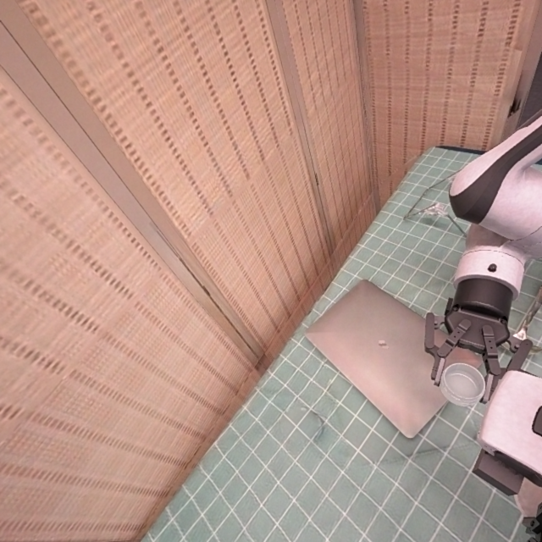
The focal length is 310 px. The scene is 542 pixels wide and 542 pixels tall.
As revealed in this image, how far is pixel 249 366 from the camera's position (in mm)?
860

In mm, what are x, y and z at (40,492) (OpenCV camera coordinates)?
(-330, 317, 446)

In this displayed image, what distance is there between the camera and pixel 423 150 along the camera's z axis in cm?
113.7

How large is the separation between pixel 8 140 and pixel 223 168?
12.95 inches

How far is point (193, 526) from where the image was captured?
0.59 m

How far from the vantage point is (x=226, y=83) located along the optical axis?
0.54 m

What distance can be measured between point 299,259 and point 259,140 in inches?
15.31

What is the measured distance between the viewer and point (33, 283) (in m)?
0.38

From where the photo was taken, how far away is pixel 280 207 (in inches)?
30.87

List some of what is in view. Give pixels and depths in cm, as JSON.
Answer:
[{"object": "silver laptop", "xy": [352, 335], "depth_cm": 70.7}, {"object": "small open jar", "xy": [462, 387], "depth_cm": 43.8}]

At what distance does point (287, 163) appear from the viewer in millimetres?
757

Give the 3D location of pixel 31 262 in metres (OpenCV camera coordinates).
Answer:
(-0.285, -0.010, 0.371)

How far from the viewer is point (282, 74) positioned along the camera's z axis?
0.66 metres

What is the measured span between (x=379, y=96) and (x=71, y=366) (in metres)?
1.19

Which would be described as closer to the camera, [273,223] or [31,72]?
[31,72]

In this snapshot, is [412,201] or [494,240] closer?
[494,240]

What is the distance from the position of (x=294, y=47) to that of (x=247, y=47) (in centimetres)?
16.7
